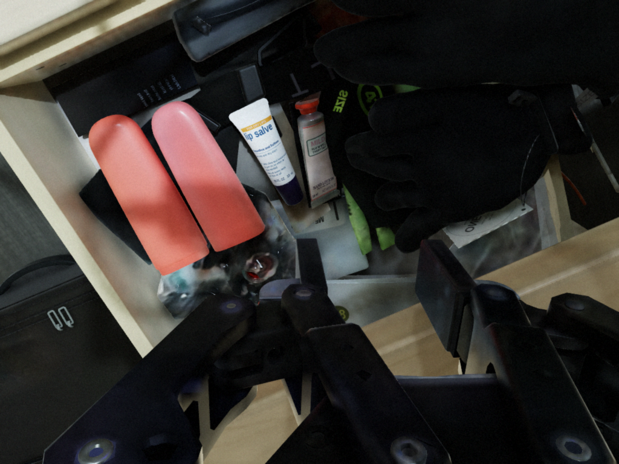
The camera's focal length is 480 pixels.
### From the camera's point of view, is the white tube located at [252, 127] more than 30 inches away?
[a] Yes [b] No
b

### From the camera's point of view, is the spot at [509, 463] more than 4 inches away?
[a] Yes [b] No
b

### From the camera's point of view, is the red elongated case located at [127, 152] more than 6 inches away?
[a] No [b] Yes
b

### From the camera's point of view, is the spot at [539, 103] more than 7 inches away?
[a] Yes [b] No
a

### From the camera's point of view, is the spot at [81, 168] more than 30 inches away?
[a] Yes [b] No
b

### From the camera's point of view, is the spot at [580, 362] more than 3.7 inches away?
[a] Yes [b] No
a

